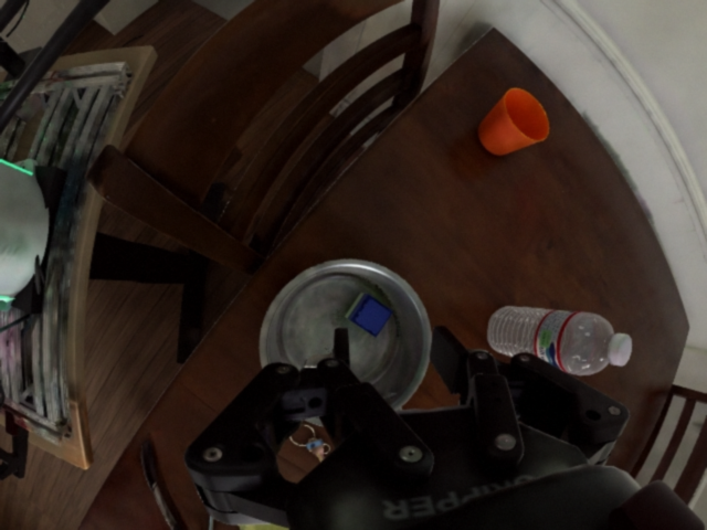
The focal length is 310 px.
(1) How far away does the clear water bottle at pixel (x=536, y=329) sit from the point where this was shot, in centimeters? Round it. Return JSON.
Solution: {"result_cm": 28}
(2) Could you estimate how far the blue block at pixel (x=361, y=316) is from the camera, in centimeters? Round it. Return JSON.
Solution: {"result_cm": 30}
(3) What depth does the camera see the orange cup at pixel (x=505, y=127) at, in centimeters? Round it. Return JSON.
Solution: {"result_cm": 32}
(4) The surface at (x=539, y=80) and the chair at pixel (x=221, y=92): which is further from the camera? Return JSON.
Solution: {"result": "surface at (x=539, y=80)"}
